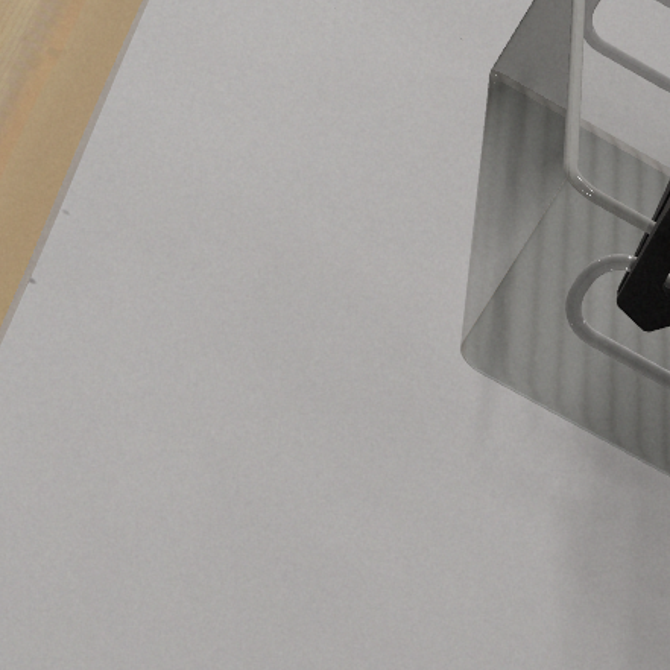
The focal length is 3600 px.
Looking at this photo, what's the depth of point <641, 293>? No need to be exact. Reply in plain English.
Maybe 110 centimetres.

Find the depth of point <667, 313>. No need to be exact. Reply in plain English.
I'd estimate 110 centimetres.

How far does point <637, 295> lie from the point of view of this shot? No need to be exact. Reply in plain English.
Roughly 110 centimetres.

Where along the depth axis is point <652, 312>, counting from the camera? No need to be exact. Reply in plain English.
That's 110 centimetres.

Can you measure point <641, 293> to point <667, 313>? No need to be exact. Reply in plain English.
About 1 centimetre, straight-line.

